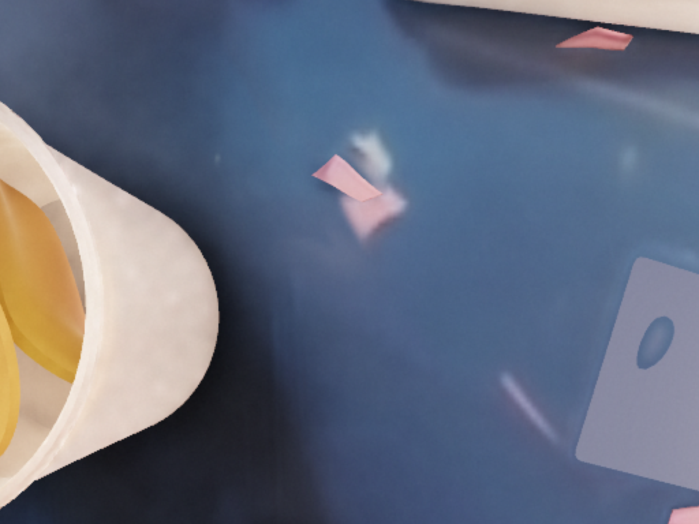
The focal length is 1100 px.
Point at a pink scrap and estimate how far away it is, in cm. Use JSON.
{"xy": [357, 190], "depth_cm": 23.7}
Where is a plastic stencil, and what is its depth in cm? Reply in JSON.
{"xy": [673, 425], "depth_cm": 23.4}
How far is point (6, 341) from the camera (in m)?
0.198
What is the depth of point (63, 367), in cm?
20.2
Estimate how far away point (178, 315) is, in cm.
21.2
